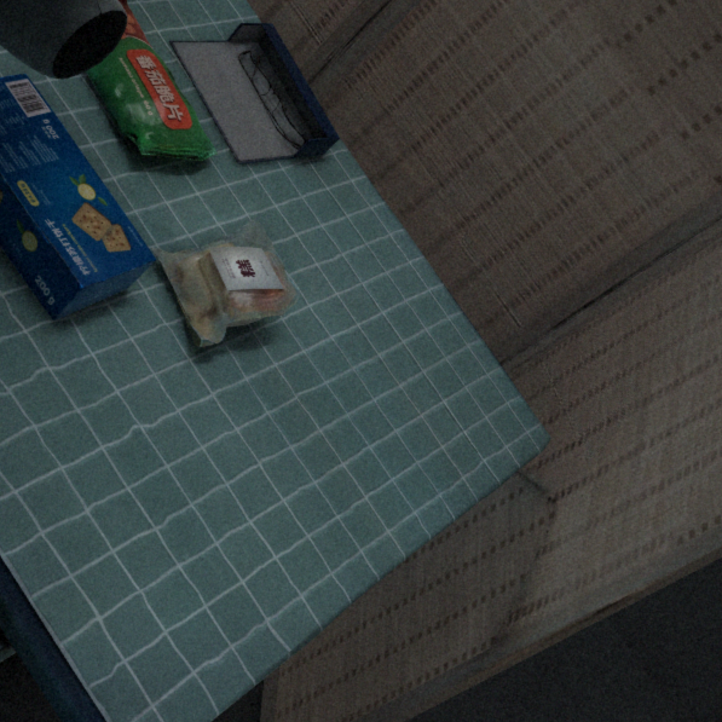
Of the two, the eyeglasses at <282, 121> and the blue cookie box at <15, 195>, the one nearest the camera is the blue cookie box.
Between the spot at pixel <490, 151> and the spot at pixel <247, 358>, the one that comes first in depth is the spot at pixel <247, 358>.
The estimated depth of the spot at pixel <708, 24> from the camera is 1.53m.
